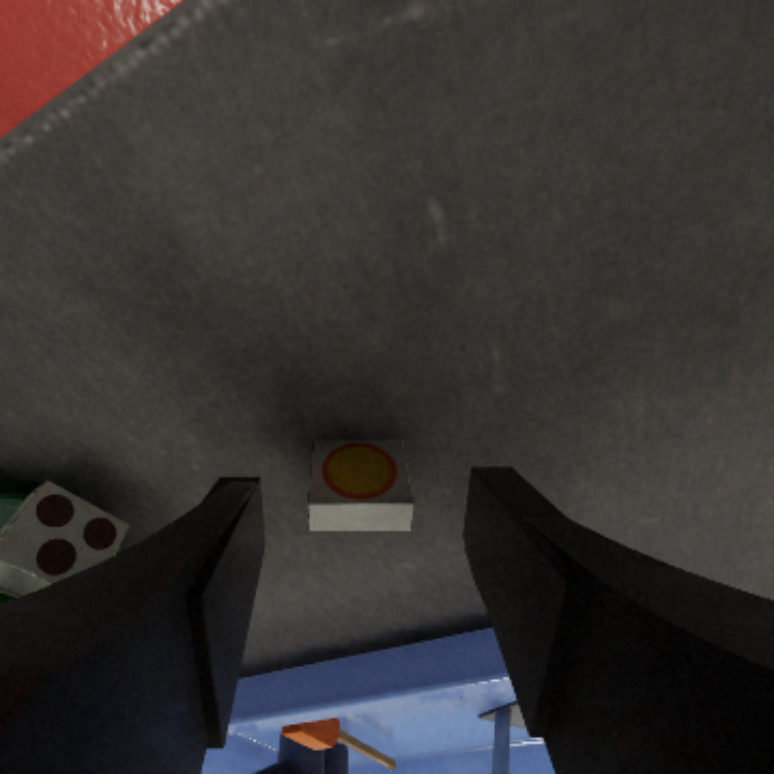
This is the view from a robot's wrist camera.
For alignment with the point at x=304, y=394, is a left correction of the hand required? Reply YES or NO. YES
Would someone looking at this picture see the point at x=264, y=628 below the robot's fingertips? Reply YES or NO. YES.
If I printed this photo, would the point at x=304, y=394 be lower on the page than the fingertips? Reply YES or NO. NO.
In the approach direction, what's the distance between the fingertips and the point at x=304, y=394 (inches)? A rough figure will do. About 1 inch along the axis.
